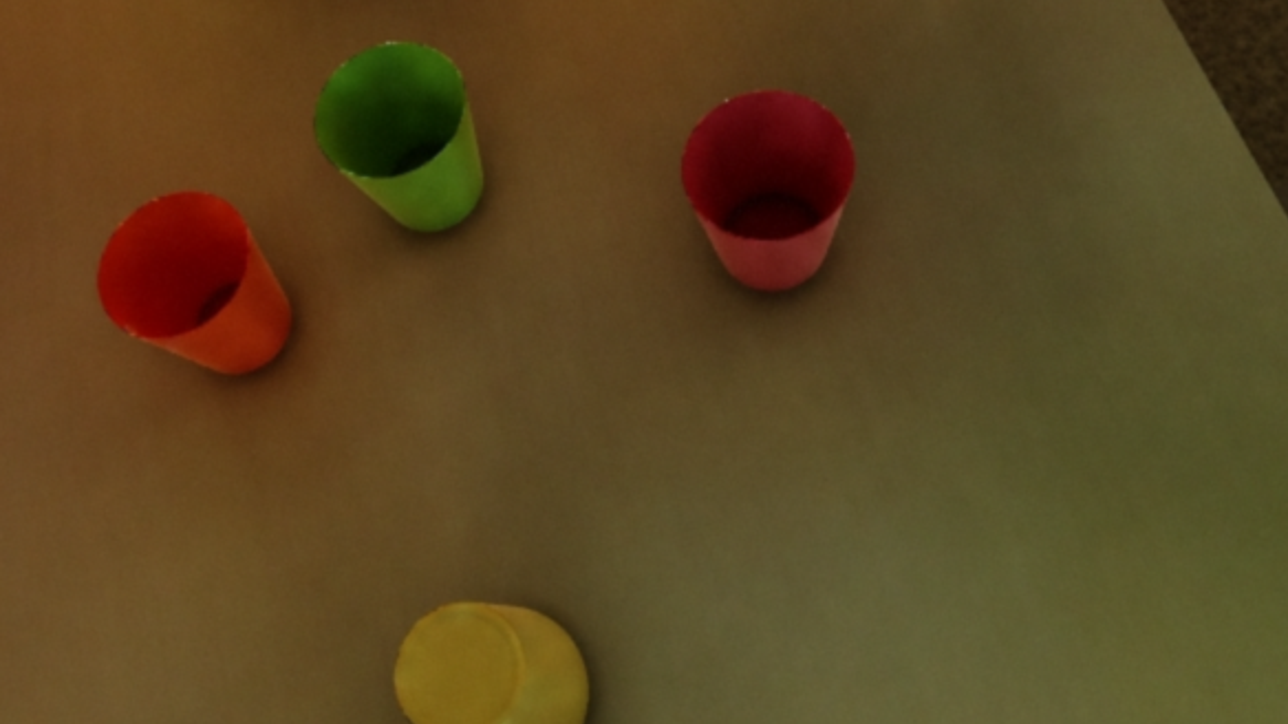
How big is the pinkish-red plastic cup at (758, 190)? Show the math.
Real size ~ 9.1 cm
Endpoints: (728, 271), (796, 93)
Size in the image = sqrt((796 - 728)**2 + (271 - 93)**2) = 191 px
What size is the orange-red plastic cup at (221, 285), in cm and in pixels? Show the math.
Real size ~ 9.6 cm
Endpoints: (110, 238), (290, 315)
Size in the image = sqrt((290 - 110)**2 + (315 - 238)**2) = 196 px
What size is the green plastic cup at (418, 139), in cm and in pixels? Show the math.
Real size ~ 9.8 cm
Endpoints: (343, 64), (478, 199)
Size in the image = sqrt((478 - 343)**2 + (199 - 64)**2) = 191 px
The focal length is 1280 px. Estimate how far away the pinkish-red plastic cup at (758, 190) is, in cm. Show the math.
Depth = focal length * real size / size in the image = 1280 * 9.1 / 191 = 61.0 cm
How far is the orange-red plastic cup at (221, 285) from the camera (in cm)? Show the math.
Depth = focal length * real size / size in the image = 1280 * 9.6 / 196 = 62.7 cm
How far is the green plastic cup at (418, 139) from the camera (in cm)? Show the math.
Depth = focal length * real size / size in the image = 1280 * 9.8 / 191 = 65.7 cm
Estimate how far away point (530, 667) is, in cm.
50.2
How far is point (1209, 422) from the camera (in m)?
0.57
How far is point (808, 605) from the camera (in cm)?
56.9
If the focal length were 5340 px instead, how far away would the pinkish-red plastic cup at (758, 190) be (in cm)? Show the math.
Depth = focal length * real size / size in the image = 5340 * 9.1 / 191 = 254.4 cm
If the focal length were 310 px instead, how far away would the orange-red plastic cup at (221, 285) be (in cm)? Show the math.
Depth = focal length * real size / size in the image = 310 * 9.6 / 196 = 15.2 cm
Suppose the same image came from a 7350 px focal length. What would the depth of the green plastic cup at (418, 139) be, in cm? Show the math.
Depth = focal length * real size / size in the image = 7350 * 9.8 / 191 = 377.1 cm
